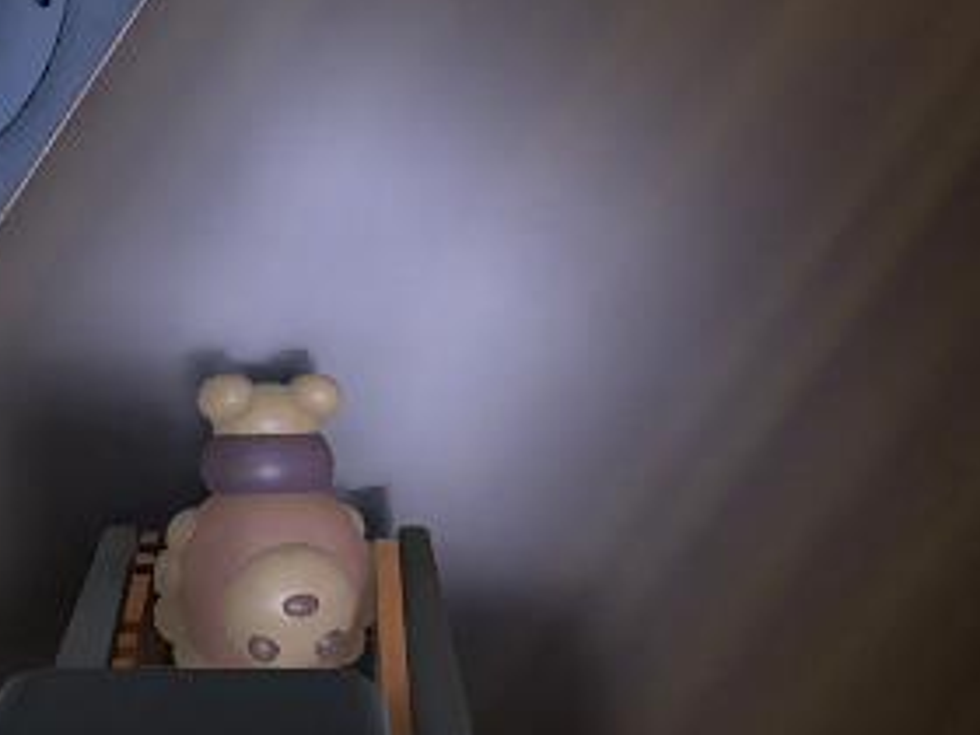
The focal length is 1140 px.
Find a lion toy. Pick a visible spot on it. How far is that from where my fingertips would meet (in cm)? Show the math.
Where the fingertips would meet: at (268, 576), depth ≈ 14.9 cm
Lion toy: at (239, 575), depth ≈ 13.3 cm
Ahead = object depth − fingertip depth = 13.3 − 14.9 = -1.6 cm
Right of the fingertips ≈ -0.2 cm
Down from the fingertips ≈ -0.2 cm
Distance = √(ahead² + right² + down²) = √((-1.6)² + (-0.2)² + (-0.2)²) = 1.6 cm
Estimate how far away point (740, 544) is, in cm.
17.2
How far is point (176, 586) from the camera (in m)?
0.138
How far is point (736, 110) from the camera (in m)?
0.161
